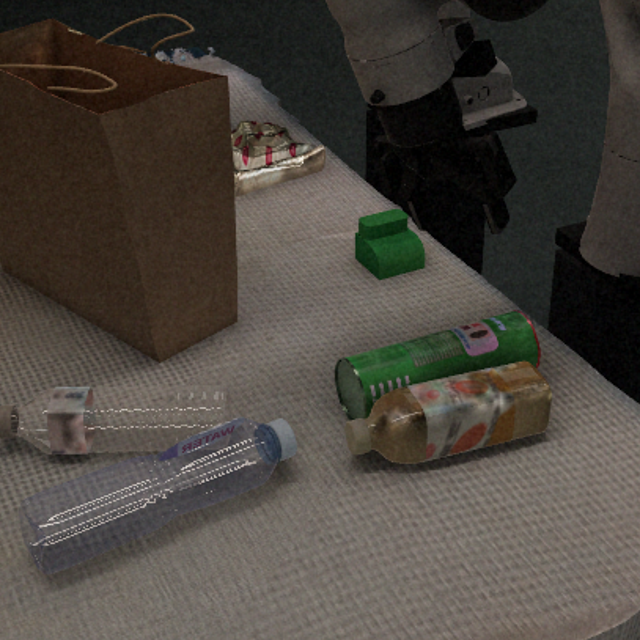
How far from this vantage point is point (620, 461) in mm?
1068

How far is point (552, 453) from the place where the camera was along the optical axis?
1080 mm

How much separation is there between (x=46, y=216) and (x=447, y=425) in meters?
0.482

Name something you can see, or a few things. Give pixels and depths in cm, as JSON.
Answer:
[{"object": "water bottle", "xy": [126, 514], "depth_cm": 96.0}, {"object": "green block", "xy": [389, 228], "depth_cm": 136.3}, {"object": "clear empty bottle", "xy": [184, 414], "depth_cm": 106.4}, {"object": "amber drink bottle", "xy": [437, 404], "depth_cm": 105.1}, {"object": "paper bag", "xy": [150, 172], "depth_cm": 111.3}, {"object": "snack pack", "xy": [257, 143], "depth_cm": 158.7}]

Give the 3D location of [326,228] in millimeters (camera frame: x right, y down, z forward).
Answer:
(8, -114, 1459)

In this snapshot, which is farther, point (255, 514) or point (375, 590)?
point (255, 514)

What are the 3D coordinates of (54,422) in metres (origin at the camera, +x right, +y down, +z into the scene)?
(-0.234, 0.089, 1.064)

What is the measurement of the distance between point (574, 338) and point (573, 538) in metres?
0.476

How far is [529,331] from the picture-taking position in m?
1.148

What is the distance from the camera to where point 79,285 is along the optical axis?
1.257 metres

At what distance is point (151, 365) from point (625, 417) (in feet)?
1.564

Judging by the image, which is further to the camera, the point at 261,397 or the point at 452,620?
the point at 261,397

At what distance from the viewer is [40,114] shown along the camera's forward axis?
3.711 ft

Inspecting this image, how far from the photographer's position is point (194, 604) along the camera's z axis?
93.5 cm

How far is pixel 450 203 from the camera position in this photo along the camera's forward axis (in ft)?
5.819

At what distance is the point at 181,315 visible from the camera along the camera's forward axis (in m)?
1.214

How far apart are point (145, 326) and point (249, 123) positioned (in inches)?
20.12

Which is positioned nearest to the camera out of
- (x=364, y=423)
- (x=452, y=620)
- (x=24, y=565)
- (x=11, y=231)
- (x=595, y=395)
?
(x=452, y=620)
